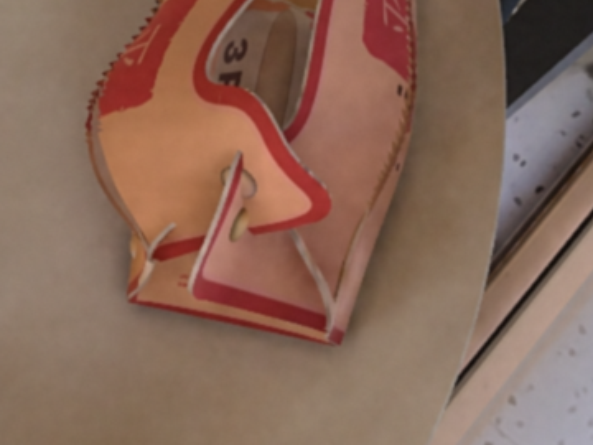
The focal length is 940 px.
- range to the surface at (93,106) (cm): 34.1
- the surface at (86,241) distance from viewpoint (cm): 39.6
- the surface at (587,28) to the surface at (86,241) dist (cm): 29.1
